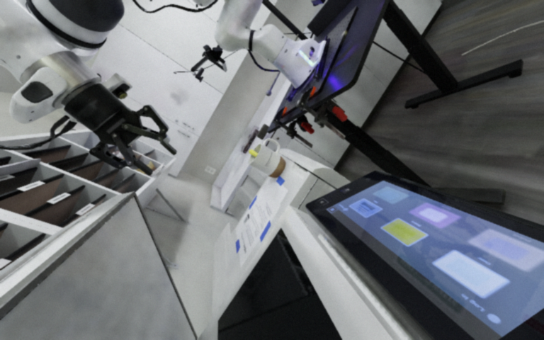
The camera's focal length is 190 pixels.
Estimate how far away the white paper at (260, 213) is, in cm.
66.0
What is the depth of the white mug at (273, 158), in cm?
72.2
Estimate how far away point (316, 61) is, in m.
0.75
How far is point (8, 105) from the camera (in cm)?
139.7
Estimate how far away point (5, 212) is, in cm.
41.9
